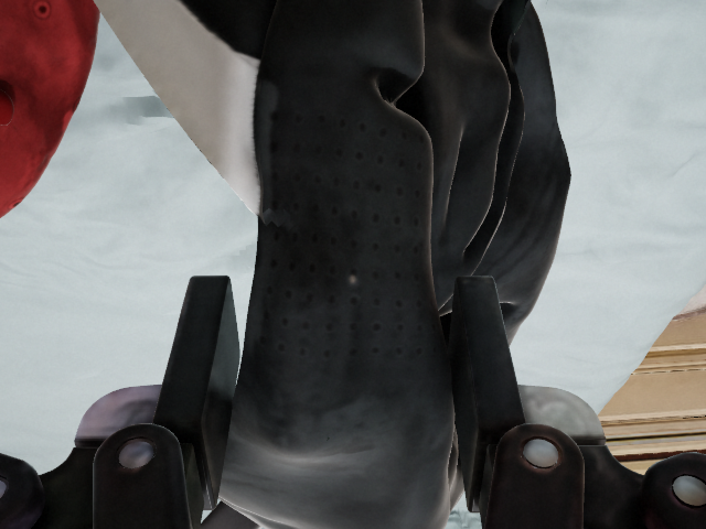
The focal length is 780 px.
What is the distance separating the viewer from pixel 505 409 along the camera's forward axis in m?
0.117

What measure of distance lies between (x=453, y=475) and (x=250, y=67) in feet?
0.402

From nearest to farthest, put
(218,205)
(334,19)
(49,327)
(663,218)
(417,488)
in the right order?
(334,19)
(417,488)
(218,205)
(663,218)
(49,327)

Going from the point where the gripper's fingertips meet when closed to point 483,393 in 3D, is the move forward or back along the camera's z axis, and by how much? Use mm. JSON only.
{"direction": "back", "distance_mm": 32}

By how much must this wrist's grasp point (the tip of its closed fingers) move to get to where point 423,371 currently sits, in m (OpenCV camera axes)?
(0.015, 0.010, -0.011)

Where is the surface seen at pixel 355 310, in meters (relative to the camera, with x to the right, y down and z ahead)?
(0.000, 0.008, 0.131)

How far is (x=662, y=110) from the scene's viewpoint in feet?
1.508

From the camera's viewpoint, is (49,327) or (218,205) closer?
(218,205)

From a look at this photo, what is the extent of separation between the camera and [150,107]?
1.489ft

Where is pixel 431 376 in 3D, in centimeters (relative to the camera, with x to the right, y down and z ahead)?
(1.4, 2.0, 14.3)

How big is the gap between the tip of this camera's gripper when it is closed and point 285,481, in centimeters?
3.7

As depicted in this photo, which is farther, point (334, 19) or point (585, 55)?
point (585, 55)

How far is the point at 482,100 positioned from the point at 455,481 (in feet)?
0.336

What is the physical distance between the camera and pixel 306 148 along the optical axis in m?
0.128

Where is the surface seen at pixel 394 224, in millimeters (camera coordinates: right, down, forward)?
(7, -7, 131)

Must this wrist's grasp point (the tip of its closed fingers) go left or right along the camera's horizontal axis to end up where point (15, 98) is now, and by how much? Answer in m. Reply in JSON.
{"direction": "left", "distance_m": 0.132}

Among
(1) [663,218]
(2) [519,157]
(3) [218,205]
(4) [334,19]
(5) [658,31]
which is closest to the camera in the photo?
(4) [334,19]

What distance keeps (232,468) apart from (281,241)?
0.191ft

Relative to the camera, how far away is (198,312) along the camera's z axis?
13.5cm

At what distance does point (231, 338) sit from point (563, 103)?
1.224ft

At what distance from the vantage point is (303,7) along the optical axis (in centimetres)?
12.6

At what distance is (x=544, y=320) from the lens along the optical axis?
0.709 metres

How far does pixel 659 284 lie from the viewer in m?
0.654

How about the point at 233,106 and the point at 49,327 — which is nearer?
the point at 233,106

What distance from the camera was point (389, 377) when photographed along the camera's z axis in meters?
0.138

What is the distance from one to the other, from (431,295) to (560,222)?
0.098 meters

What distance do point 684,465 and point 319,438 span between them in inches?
2.39
